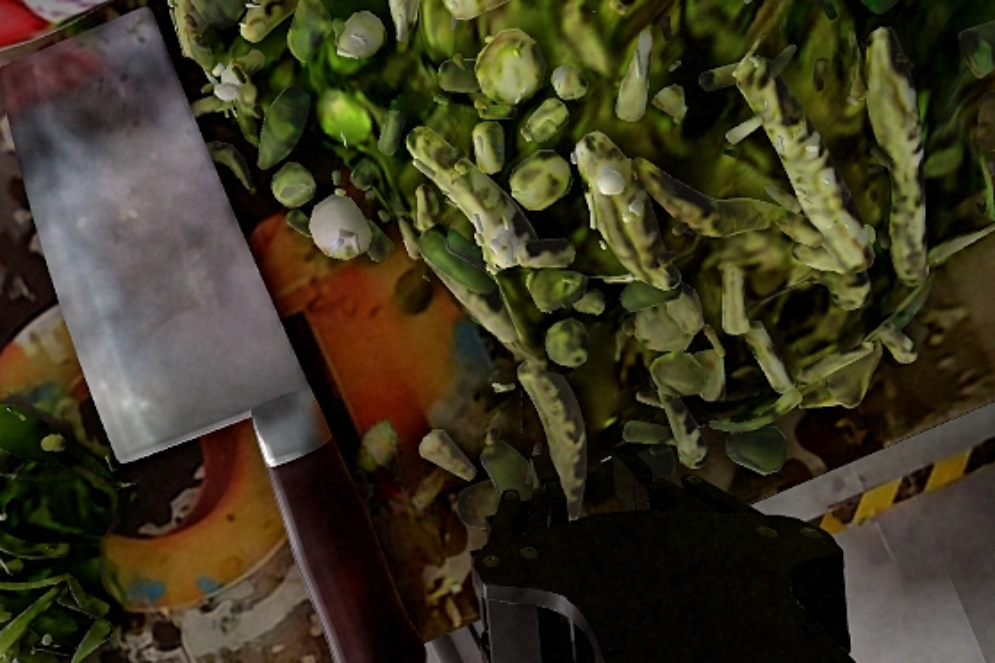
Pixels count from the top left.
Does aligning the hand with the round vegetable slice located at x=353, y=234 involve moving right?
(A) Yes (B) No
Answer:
B
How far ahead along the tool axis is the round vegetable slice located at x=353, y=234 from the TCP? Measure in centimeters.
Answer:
0.9 centimeters
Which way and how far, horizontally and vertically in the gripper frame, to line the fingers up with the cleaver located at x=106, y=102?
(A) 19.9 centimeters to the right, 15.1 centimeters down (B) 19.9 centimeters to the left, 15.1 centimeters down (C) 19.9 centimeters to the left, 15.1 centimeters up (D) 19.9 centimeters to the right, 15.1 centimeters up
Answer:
C
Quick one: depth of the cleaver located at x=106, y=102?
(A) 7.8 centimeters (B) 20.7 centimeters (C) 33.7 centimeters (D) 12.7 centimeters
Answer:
B
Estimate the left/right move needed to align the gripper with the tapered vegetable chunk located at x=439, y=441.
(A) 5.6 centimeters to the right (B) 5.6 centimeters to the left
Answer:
B
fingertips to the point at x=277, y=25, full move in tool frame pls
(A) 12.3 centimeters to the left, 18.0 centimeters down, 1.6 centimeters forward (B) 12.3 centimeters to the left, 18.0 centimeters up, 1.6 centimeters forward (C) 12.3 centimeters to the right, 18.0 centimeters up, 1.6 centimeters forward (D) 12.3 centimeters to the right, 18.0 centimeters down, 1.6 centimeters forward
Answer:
B
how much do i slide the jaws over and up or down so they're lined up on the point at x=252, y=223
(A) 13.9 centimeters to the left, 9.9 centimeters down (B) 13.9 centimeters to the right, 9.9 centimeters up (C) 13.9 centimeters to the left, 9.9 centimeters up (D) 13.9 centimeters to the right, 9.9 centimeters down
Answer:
C
